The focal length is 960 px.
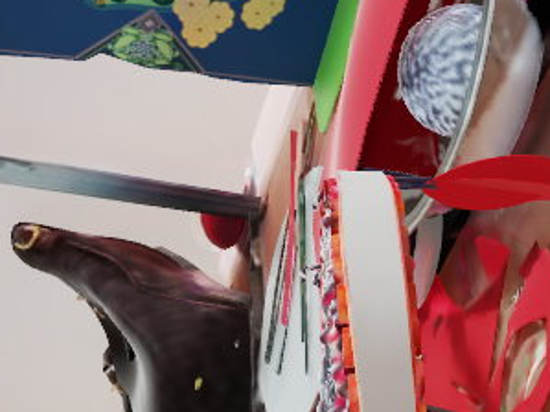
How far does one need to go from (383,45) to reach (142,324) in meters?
0.415

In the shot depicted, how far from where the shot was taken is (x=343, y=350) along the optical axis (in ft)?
0.634

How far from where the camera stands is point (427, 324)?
46.6 centimetres

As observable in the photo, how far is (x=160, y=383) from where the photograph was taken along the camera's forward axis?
2.480 feet

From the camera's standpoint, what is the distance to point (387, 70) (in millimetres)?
496

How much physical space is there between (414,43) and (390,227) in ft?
0.616

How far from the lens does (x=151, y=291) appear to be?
815mm

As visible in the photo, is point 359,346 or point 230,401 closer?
point 359,346

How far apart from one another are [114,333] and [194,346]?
0.296 meters

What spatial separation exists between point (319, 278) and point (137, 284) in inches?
21.50

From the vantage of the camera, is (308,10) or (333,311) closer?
(333,311)

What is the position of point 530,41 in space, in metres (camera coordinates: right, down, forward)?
(0.099, -0.064, 0.366)

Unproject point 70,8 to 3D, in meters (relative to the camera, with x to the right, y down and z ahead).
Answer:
(-0.146, -0.142, 0.699)

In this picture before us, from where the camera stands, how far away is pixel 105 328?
1040 millimetres

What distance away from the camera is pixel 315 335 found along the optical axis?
25.47 inches

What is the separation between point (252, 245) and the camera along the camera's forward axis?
2.829ft

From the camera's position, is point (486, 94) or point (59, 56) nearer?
point (486, 94)
